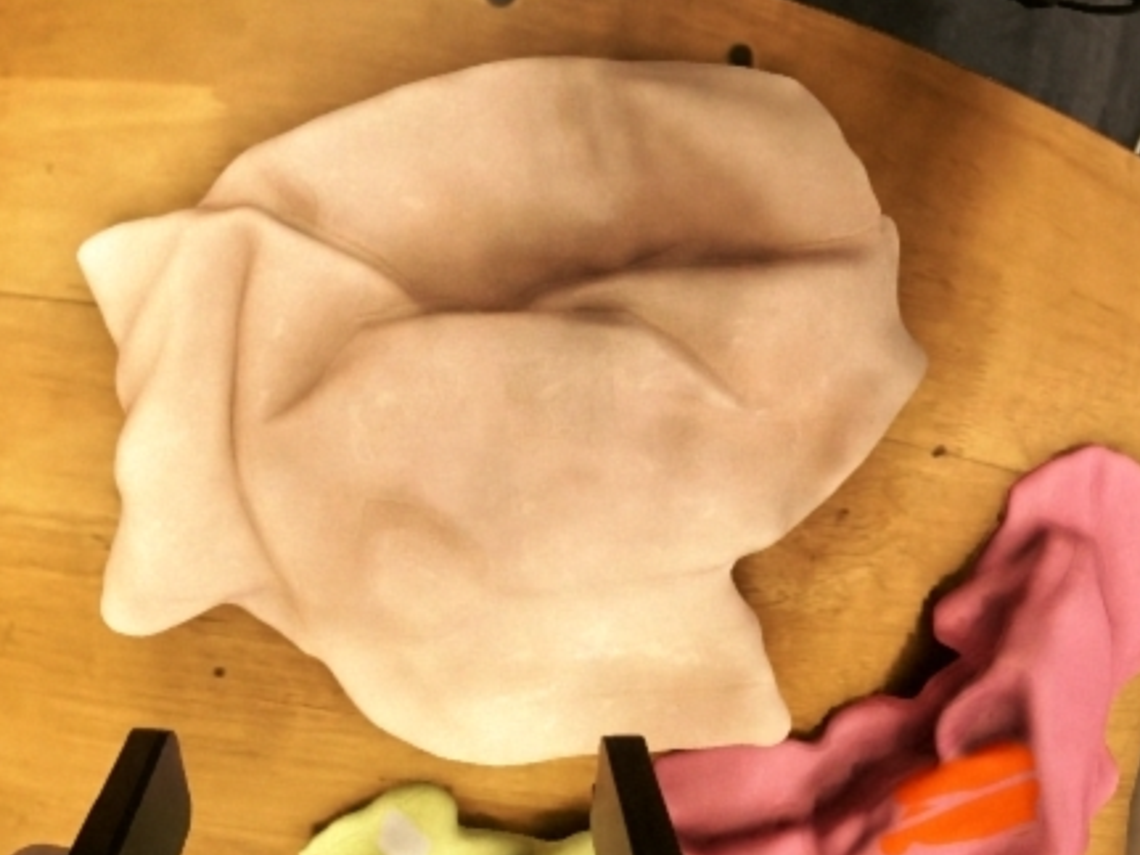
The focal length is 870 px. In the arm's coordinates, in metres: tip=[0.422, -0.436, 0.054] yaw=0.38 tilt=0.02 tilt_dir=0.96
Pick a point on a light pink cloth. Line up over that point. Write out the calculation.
Light pink cloth: pixel (530, 549)
Where the gripper would land: (406, 517)
Gap right in the picture ~ 0.035 m
Gap up in the picture ~ -0.007 m
Picture right, in the arm's axes = (cos(yaw), sin(yaw)) = (cos(0.38), sin(0.38)) = (0.929, 0.371)
Picture up, in the arm's axes = (-sin(yaw), cos(yaw)) = (-0.371, 0.929)
Move = gap right * picture right + gap up * picture up = 0.035 * (0.929, 0.371) + (-0.007) * (-0.371, 0.929) = (0.035, 0.006) m
New position = tip + move = (0.422, -0.436) + (0.035, 0.006) = (0.457, -0.430) m
Distance to move = sqrt(0.035**2 + 0.006**2) = 0.036 m
Lined up to begin with (within 0.02 m)? 0.036 >= 0.02, so no
